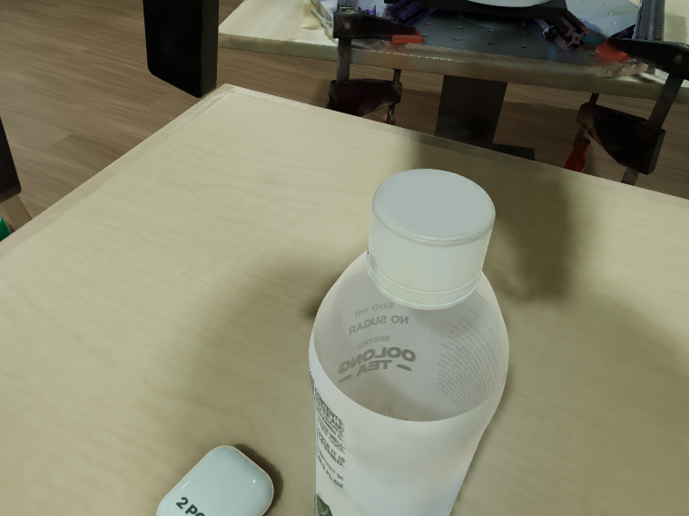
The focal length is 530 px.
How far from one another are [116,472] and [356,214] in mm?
267

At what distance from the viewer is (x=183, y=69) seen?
15.5cm

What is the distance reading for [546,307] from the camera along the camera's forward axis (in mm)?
385

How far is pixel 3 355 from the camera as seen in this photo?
343mm

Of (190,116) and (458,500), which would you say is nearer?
(458,500)

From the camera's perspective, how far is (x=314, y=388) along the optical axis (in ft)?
0.553

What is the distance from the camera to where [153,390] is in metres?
0.327

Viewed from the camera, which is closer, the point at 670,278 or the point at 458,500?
the point at 458,500

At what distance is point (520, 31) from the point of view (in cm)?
66.6

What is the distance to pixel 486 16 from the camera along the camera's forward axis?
2.302 feet

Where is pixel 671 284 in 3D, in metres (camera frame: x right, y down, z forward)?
(0.253, 0.020, 0.406)

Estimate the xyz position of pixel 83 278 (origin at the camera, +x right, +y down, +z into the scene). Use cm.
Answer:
(-19.6, 1.6, 39.4)

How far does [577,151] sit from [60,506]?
2.213 feet

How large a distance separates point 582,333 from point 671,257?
12.8 cm

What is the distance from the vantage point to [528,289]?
39.8 cm

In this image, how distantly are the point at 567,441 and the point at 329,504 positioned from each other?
168mm

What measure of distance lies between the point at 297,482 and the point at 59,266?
253mm

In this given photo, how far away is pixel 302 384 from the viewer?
1.094 feet

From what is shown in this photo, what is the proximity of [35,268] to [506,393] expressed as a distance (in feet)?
1.158

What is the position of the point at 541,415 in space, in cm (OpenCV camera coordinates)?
(12.1, 9.7, 32.2)

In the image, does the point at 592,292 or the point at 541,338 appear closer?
the point at 541,338

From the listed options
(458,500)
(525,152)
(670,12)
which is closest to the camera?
(458,500)

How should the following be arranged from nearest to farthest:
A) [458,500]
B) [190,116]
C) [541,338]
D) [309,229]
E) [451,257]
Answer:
1. [451,257]
2. [458,500]
3. [541,338]
4. [309,229]
5. [190,116]
